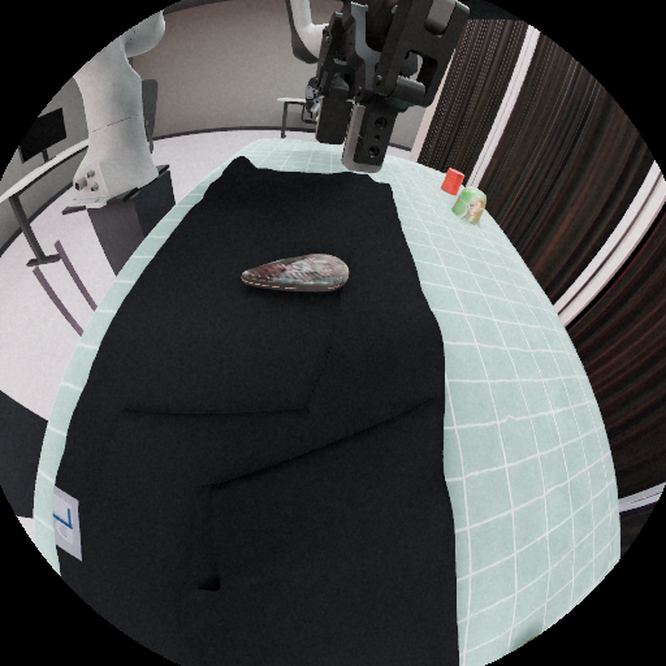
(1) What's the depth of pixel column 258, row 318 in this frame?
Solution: 18.4 centimeters
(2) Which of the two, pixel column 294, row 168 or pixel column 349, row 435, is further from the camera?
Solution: pixel column 294, row 168
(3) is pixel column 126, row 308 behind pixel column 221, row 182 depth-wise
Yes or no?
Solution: no
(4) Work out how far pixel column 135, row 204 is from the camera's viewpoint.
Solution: 30.9 centimeters
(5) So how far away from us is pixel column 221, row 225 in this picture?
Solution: 25.0 centimeters
